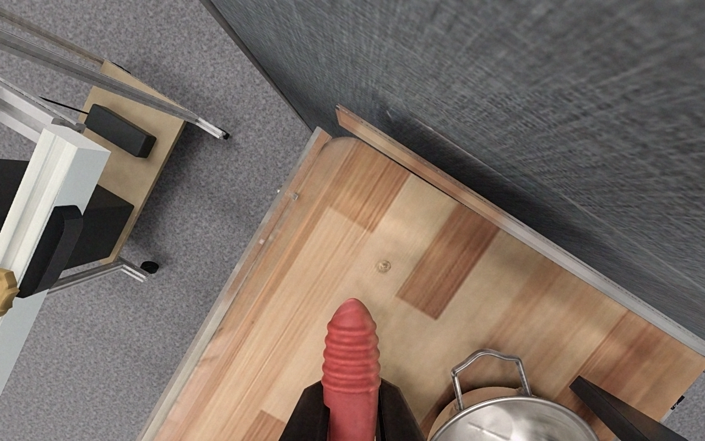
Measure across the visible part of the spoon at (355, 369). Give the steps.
True size ≈ 2.3 cm
Edge pixels: (322, 369), (380, 369)
Size in the image = 380 − 322 = 58 px
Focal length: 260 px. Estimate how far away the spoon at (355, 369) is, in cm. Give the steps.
Depth = focal length × true size / size in the image = 260 × 2.3 / 58 = 10.3 cm
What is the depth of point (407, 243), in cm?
15.3
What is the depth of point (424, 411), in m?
0.167
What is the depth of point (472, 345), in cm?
16.1
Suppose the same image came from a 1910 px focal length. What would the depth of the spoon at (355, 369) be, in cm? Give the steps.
Depth = focal length × true size / size in the image = 1910 × 2.3 / 58 = 75.7 cm
